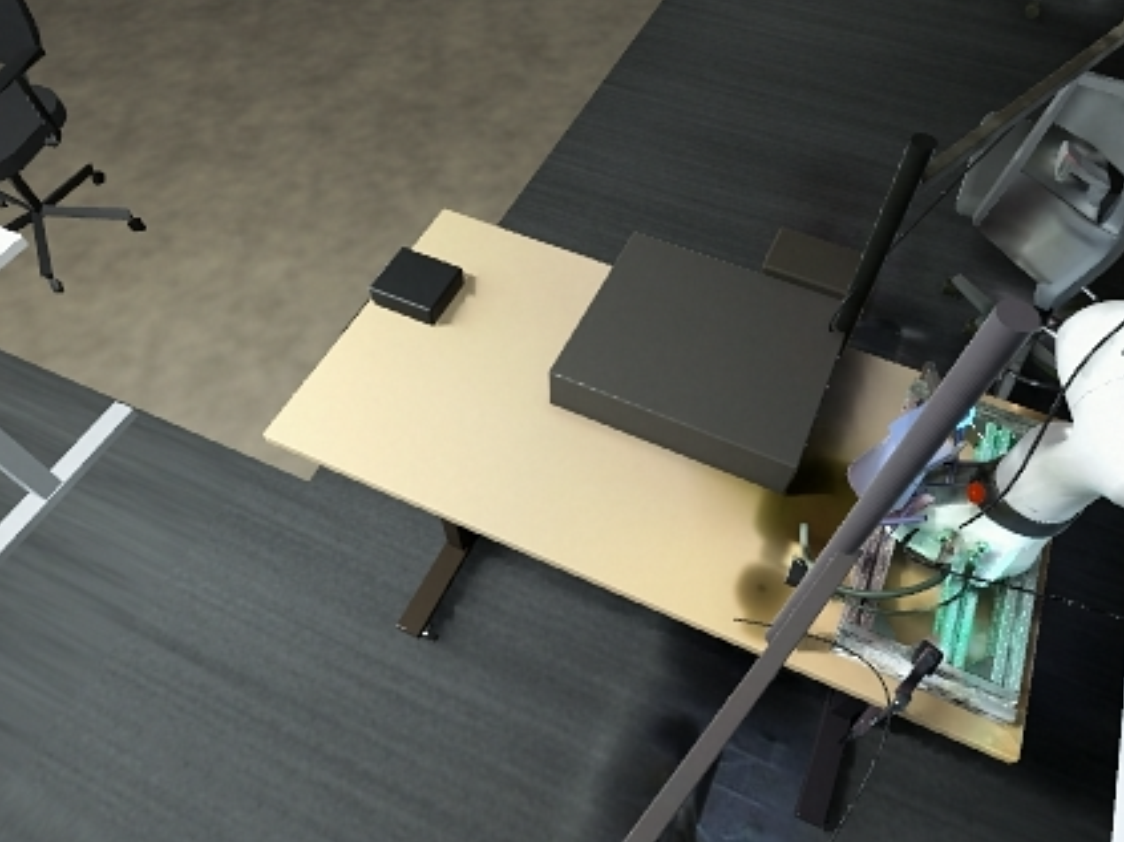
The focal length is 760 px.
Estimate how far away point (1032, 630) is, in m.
1.112
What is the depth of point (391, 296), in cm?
135.9
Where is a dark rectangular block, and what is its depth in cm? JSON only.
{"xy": [803, 266], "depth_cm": 133.6}
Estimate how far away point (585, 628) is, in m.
2.075
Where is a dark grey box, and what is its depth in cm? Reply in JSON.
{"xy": [748, 367], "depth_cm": 123.6}
